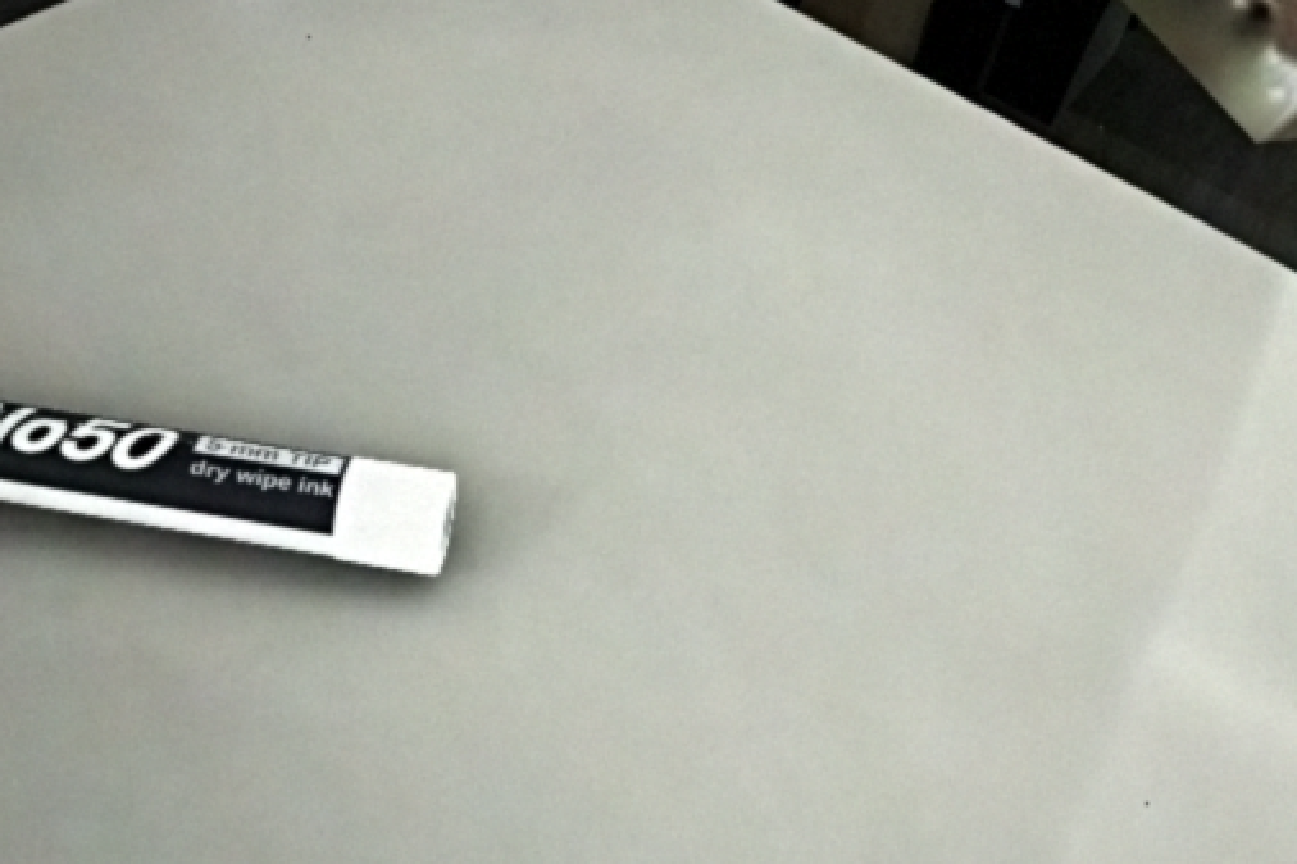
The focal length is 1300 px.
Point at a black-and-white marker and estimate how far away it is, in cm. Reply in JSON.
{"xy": [178, 465], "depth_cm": 21.5}
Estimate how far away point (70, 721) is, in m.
0.201
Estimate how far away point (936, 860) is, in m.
0.224
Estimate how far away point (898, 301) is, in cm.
32.0
